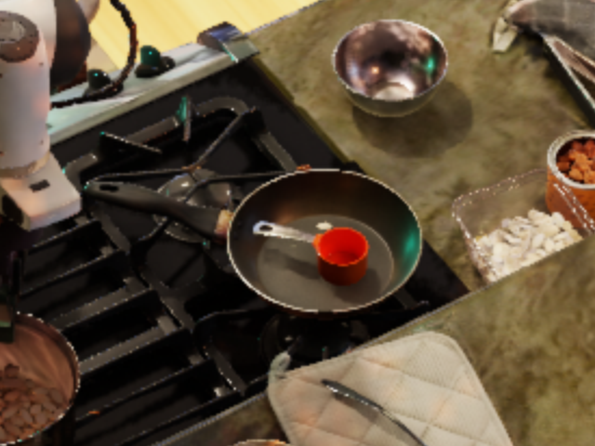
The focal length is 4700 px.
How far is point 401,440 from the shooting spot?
4.56 meters

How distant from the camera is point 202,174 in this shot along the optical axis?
16.414 feet

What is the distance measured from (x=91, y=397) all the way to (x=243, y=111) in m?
0.42

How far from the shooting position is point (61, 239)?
16.104ft

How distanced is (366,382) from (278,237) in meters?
0.34

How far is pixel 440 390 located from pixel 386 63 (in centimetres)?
63.6

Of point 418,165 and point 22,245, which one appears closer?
point 22,245

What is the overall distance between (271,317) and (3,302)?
410 mm

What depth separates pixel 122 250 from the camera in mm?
4894

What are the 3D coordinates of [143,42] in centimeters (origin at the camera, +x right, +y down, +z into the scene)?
(-21.1, -24.8, 646.5)

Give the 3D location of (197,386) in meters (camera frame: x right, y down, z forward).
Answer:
(-0.102, 0.168, 4.837)

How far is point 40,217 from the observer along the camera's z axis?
14.808 feet

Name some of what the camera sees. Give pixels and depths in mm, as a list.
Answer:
- shiny metal bowl (388, 79): 5138 mm
- grate (78, 221): 4961 mm
- white pot holder (455, 399): 4597 mm

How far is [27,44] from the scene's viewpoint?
4483mm

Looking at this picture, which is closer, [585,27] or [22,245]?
[22,245]

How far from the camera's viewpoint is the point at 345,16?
5.21 meters

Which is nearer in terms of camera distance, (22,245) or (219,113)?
(22,245)

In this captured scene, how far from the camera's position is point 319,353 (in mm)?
4831
